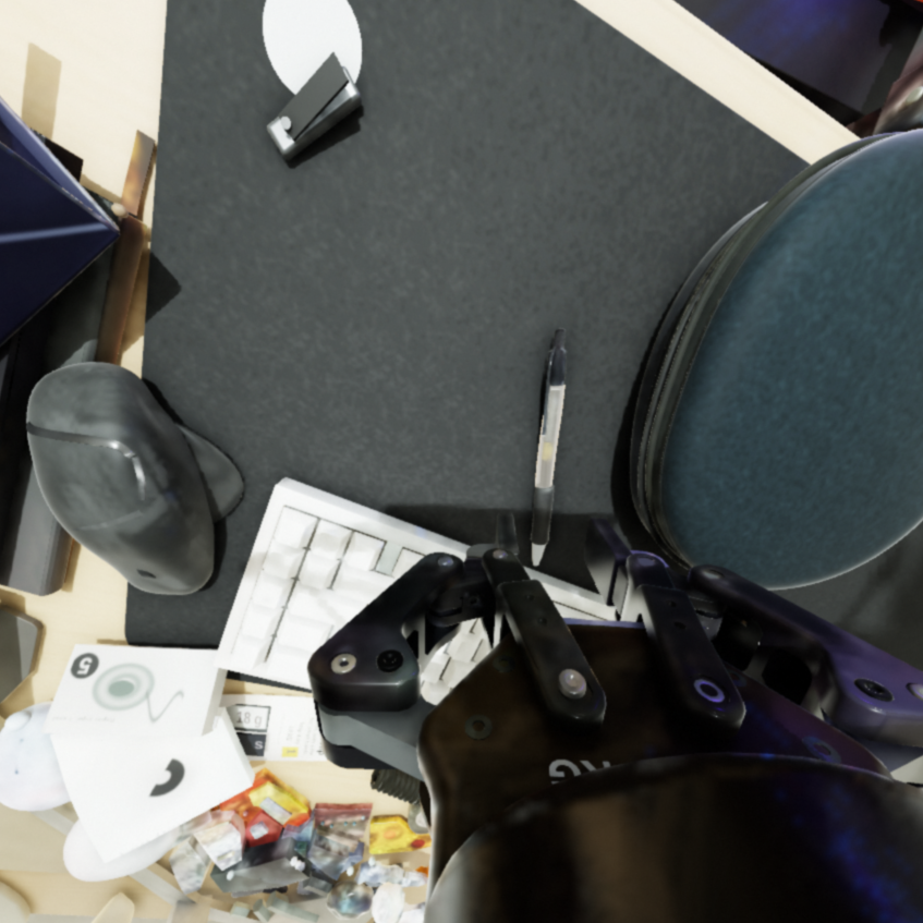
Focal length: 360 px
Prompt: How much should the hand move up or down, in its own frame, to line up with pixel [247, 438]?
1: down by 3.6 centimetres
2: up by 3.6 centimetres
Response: 2

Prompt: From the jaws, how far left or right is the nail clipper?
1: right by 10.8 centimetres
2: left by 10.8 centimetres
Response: 2

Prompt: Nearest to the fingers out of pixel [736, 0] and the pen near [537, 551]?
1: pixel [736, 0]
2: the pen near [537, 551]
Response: 2

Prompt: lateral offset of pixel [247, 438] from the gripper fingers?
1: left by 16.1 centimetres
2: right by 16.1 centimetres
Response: 1

